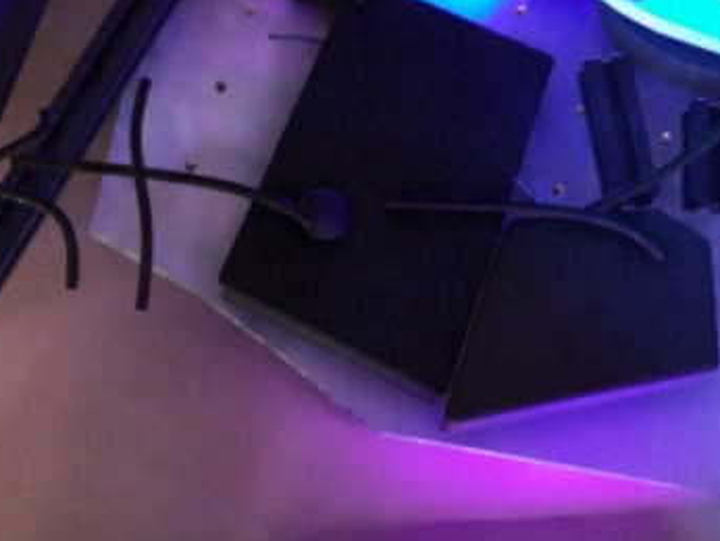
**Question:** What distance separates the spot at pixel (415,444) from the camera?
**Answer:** ~638 mm.

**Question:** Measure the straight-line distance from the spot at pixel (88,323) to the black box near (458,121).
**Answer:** ~185 mm.

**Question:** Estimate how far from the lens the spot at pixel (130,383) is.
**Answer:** ~638 mm.

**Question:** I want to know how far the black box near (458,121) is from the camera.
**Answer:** ~632 mm.

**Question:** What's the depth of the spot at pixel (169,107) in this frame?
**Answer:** ~661 mm.

